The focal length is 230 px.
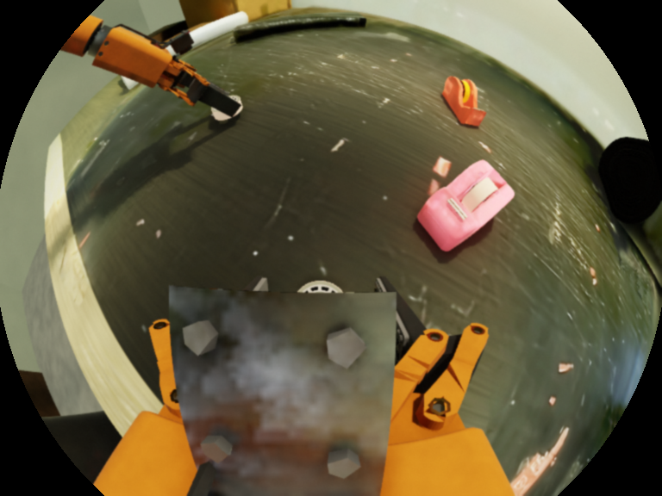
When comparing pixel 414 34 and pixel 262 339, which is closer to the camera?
pixel 262 339

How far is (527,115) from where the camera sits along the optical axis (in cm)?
32.1

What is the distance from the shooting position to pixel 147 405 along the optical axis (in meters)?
0.141

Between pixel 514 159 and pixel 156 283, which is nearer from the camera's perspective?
pixel 156 283

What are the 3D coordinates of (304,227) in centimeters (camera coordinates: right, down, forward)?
(-2.4, -1.9, 21.1)

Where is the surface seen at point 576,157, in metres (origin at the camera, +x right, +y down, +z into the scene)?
(0.572, -0.212, 0.288)

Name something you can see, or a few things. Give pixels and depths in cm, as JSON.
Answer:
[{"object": "orange tape dispenser", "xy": [456, 99], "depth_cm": 27.3}, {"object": "pink tape dispenser", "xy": [437, 213], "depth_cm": 18.6}]

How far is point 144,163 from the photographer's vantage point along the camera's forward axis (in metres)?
0.256

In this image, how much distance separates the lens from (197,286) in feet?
0.621

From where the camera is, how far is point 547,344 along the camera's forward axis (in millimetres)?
160

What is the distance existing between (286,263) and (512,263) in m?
0.235

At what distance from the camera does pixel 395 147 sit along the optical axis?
25.2 cm

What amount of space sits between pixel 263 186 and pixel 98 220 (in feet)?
0.914

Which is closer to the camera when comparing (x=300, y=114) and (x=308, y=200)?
(x=308, y=200)

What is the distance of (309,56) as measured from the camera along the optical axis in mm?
363

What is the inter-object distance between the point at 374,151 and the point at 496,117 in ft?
0.944

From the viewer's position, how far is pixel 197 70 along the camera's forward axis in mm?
377

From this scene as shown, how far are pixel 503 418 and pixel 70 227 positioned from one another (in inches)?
26.23
